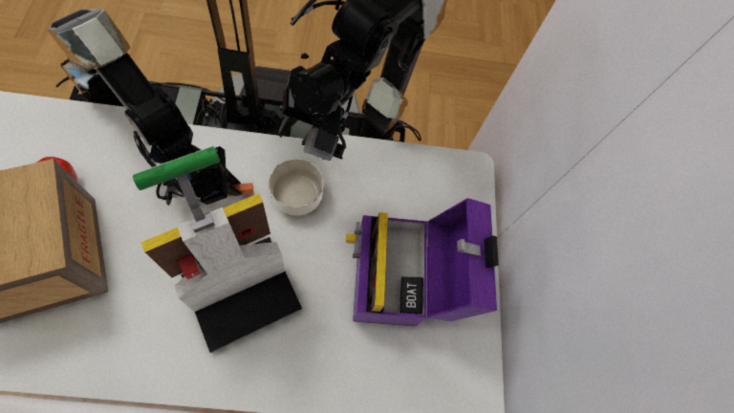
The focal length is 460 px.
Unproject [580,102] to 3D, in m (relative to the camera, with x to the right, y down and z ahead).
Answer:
(0.345, -0.168, 0.739)

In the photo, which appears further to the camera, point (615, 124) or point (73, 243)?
point (73, 243)

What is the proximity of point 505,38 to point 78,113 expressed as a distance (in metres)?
1.89

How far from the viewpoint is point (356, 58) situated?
0.64m

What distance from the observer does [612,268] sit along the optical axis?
0.58m

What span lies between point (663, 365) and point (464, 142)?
154.2 centimetres

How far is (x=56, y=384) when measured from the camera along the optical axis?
2.583 ft

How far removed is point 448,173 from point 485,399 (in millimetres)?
476

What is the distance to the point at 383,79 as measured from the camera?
0.93 metres

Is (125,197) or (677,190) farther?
(125,197)

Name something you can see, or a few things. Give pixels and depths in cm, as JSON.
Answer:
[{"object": "boat label", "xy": [412, 294], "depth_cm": 83.8}, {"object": "case", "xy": [452, 270], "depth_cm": 85.6}, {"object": "stand", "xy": [226, 303], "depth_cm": 85.8}, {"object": "bowl", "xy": [295, 175], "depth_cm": 99.2}]

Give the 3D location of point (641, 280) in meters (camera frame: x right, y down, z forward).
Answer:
(0.315, 0.085, 0.525)

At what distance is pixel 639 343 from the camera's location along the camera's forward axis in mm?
513

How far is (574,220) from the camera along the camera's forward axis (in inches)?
27.44

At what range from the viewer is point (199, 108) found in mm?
1184

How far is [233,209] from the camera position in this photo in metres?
0.65

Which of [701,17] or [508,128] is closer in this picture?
[701,17]

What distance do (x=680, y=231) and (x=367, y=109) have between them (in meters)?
0.69
